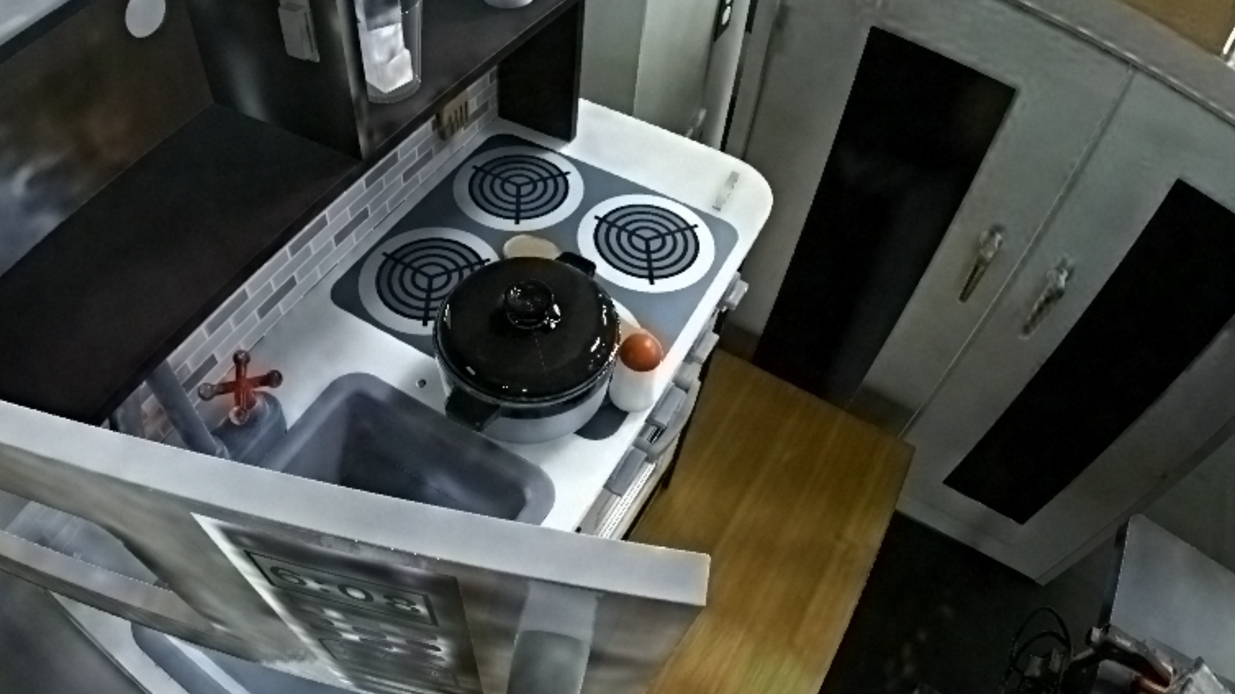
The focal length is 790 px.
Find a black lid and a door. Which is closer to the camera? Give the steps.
Black lid: pixel (549, 336), depth ≈ 49.5 cm
Door: pixel (369, 598), depth ≈ 14.0 cm
Compare the depths: 14.0 < 49.5
Closer: door
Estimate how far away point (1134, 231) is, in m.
0.77
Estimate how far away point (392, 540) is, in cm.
11.6
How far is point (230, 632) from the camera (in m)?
0.21
